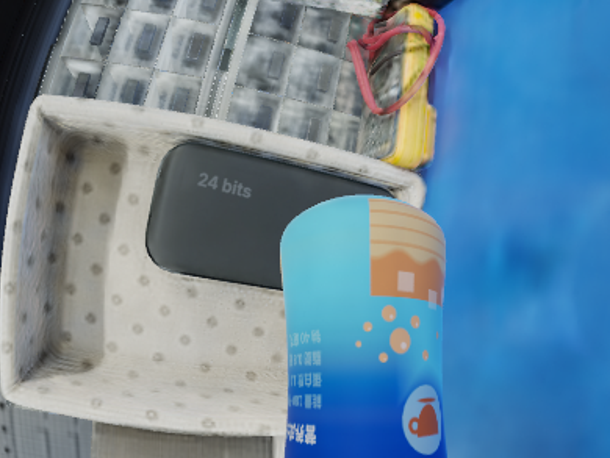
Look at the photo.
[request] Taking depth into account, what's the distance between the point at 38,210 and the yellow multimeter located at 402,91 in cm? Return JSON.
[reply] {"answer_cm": 32.9}
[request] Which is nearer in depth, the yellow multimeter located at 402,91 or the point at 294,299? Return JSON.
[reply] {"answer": "point at 294,299"}
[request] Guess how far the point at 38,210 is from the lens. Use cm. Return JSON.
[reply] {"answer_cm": 30.1}
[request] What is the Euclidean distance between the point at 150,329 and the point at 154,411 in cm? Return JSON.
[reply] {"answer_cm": 9.0}
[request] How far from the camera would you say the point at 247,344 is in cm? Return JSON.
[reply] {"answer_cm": 40.1}
